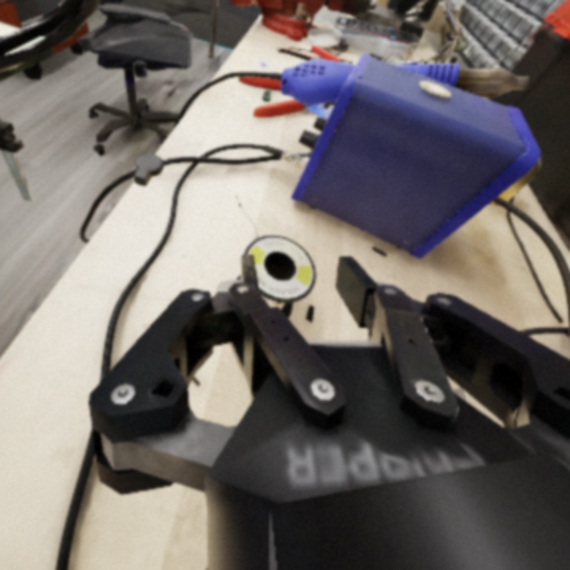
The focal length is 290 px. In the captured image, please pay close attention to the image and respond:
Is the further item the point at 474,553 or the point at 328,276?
the point at 328,276

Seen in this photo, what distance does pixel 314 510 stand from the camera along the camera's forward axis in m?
0.050

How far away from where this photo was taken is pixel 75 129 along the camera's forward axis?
1367 millimetres

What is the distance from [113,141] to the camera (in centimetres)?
141.8

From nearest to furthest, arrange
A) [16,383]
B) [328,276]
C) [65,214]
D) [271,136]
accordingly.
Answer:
[16,383]
[328,276]
[271,136]
[65,214]

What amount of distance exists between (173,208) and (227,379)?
0.159m

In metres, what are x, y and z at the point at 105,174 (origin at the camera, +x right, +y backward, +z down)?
(-0.969, -1.308, -0.608)

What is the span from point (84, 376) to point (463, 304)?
0.708ft

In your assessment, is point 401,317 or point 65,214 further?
point 65,214

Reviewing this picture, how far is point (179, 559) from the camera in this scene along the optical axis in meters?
0.181

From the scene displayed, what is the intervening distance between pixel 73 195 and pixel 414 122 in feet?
5.056

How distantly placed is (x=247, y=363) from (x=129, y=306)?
15.1 cm

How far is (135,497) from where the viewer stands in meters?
0.182

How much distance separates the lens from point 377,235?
32.5 cm

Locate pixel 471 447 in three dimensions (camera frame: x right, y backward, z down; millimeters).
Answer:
(38, -81, 31)

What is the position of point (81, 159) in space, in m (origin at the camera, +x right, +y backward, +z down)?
(-1.121, -1.299, -0.706)

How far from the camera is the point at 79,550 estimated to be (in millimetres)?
166

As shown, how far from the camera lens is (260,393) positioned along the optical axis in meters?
0.088

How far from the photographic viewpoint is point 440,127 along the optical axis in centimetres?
22.1

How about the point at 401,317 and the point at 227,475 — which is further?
the point at 401,317

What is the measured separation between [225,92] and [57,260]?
110.8cm

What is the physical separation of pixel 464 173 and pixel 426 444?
238 millimetres

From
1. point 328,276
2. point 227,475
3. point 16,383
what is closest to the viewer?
point 227,475
